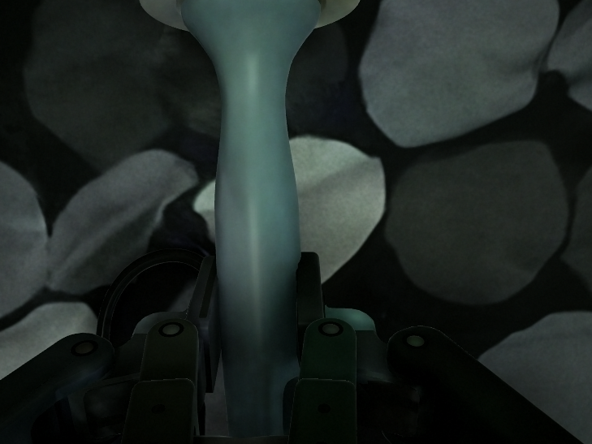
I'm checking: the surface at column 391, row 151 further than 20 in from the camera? No
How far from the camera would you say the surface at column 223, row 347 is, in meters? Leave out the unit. 0.163
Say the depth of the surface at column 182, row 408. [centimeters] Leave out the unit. 10.7
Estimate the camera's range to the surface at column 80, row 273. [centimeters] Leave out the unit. 26.8
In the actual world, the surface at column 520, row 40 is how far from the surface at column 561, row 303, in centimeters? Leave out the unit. 11.5
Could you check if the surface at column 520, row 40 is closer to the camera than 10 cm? No
